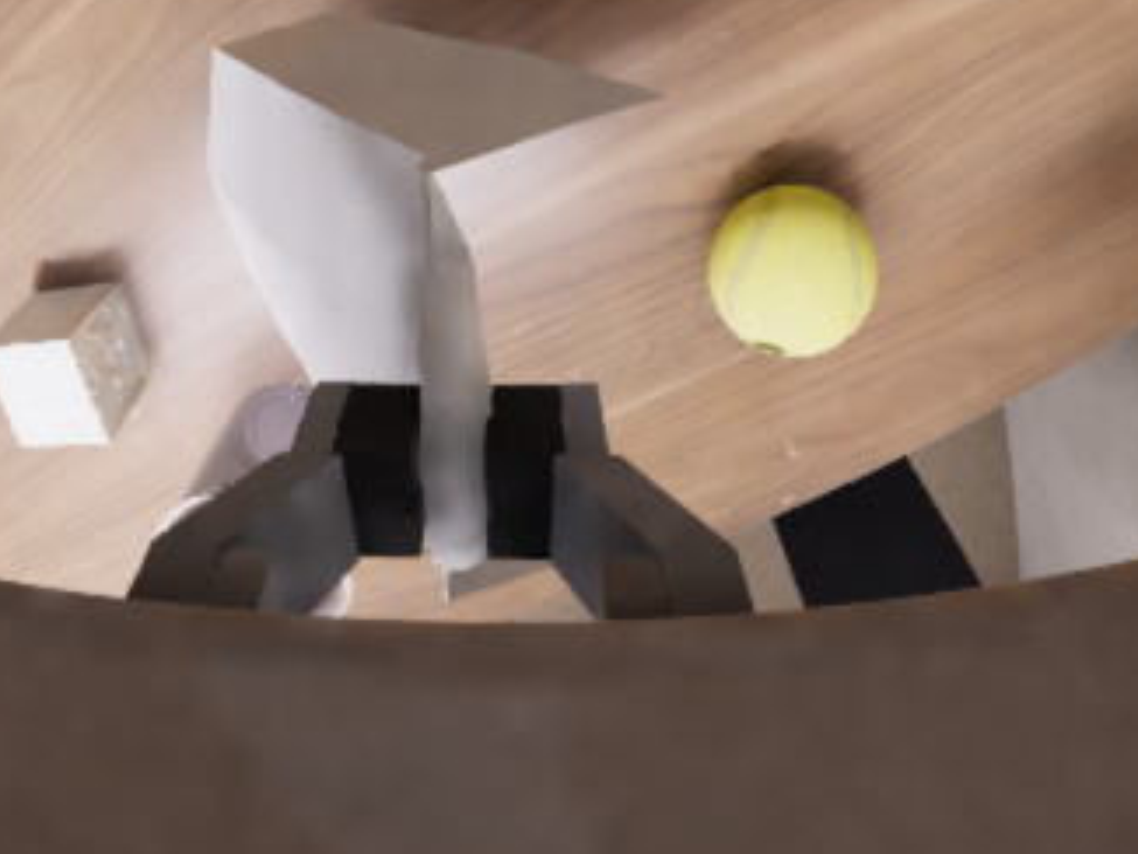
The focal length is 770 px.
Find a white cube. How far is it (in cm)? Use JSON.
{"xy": [54, 355], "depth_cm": 27.7}
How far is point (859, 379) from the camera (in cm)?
35.0
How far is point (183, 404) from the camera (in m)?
0.35
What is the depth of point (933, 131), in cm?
28.6
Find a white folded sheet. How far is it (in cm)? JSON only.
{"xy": [330, 152], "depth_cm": 11.6}
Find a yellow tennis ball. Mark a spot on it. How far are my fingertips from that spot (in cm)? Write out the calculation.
Where the fingertips would meet: at (459, 417), depth ≈ 10.7 cm
Yellow tennis ball: at (786, 253), depth ≈ 25.3 cm
Ahead = object depth - fingertip depth = 25.3 - 10.7 = 14.6 cm
Right of the fingertips ≈ 10.2 cm
Down from the fingertips ≈ -4.1 cm
Straight-line distance = sqrt(ahead^2 + right^2 + down^2) = sqrt(14.6^2 + 10.2^2 + (-4.1)^2) = 18.3 cm
